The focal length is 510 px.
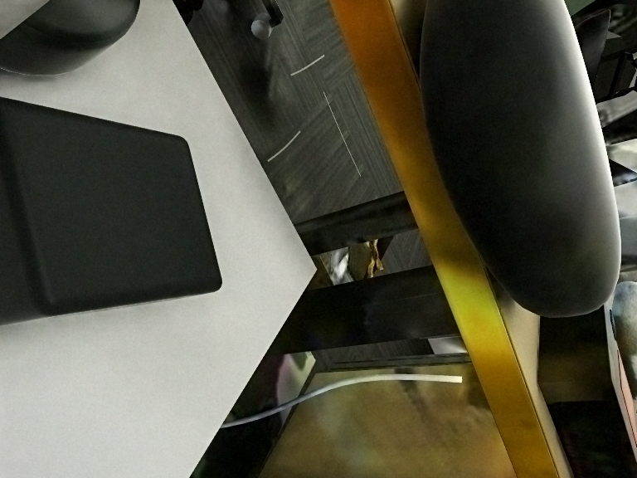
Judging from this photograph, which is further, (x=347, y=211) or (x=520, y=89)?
(x=347, y=211)

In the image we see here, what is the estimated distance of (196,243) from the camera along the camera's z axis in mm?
207

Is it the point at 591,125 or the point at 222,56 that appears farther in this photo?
the point at 222,56

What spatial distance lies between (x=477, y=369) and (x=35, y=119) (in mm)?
293

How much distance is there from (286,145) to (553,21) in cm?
135.2

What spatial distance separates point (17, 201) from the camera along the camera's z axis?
0.493 ft

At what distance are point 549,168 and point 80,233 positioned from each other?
17.5cm

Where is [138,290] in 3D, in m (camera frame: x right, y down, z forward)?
(-0.063, 0.018, 0.178)

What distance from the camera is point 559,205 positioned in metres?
0.214

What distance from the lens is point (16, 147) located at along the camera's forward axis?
15.1cm

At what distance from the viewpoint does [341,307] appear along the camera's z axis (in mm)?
610

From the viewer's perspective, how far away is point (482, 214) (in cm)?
22.5

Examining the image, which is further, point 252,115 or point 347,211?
point 252,115

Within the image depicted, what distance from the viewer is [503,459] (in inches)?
37.39

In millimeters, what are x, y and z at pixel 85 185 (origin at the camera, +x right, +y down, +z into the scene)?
(-76, -18, 169)

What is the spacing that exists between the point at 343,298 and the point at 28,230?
19.44 inches

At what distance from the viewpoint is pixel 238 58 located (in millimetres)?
1427
